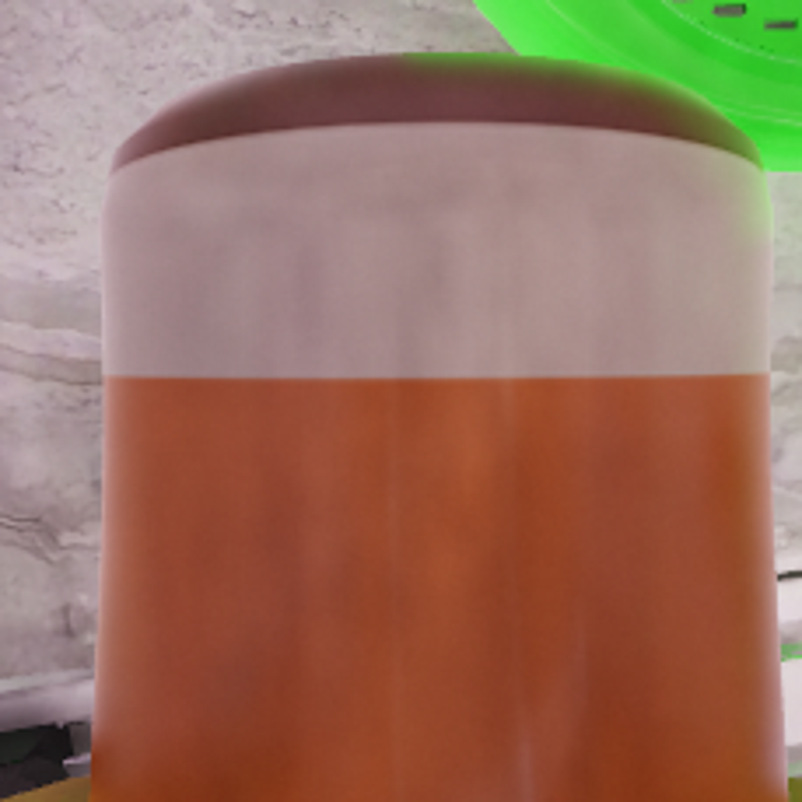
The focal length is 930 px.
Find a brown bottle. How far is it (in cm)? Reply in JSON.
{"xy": [436, 365], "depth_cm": 5.3}
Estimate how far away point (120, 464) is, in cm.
6.4
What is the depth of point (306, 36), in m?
0.221
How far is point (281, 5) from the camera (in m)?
0.221
